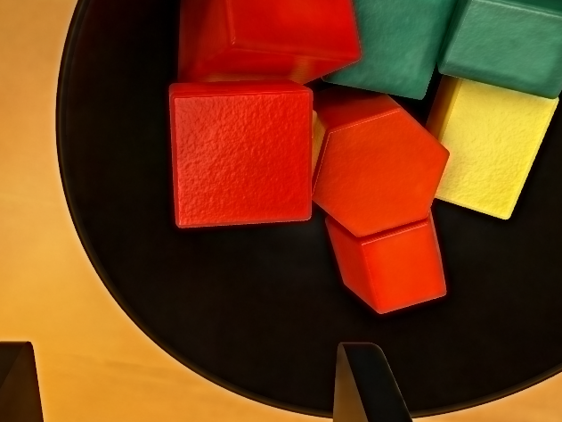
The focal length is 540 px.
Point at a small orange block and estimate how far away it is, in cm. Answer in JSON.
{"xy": [407, 274], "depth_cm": 16.7}
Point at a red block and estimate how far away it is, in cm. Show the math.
Location: (221, 141)
Opposite edges: (240, 80), (246, 223)
Size in the image = √((246 − 240)² + (223 − 80)²) = 143 px
Real size ≈ 3.8 cm
Depth = focal length × real size / size in the image = 540 × 3.8 / 143 = 14.3 cm
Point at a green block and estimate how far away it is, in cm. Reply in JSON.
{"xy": [506, 24], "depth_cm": 14.2}
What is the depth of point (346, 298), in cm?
19.7
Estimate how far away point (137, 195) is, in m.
0.173
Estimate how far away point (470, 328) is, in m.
0.178
